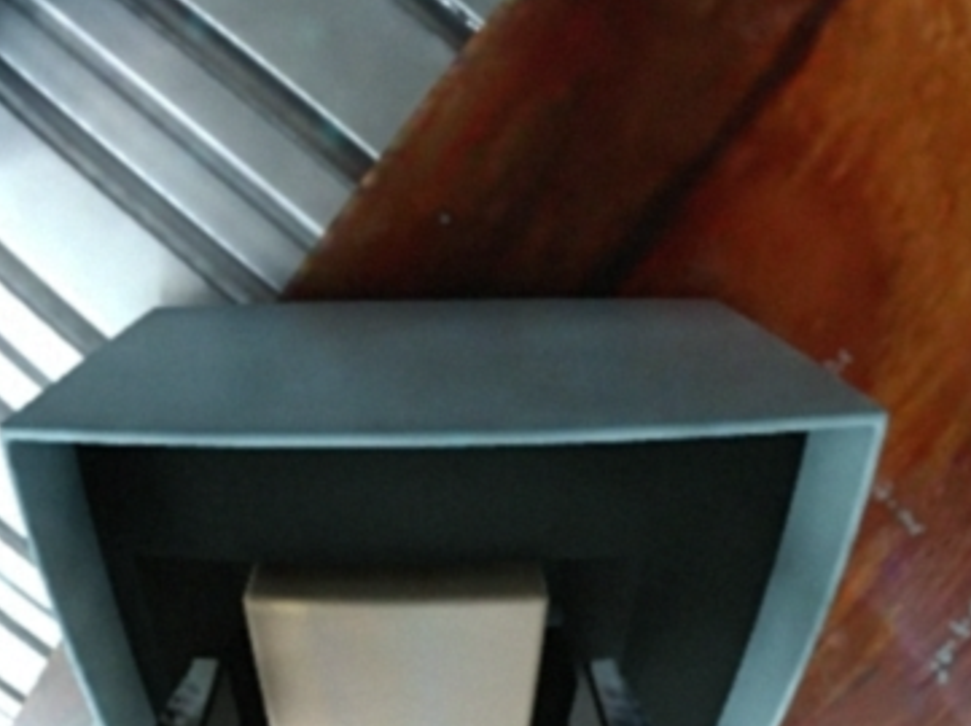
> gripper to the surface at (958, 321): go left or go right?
Should be right.
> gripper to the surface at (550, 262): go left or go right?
Should be right.
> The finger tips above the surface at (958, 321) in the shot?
No.
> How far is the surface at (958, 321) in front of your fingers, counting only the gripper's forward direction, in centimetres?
Around 5.4 cm forward.
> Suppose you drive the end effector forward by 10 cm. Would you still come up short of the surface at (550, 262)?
no
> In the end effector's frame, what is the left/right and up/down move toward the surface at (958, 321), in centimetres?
Shift 17.5 cm right and 6.3 cm up.
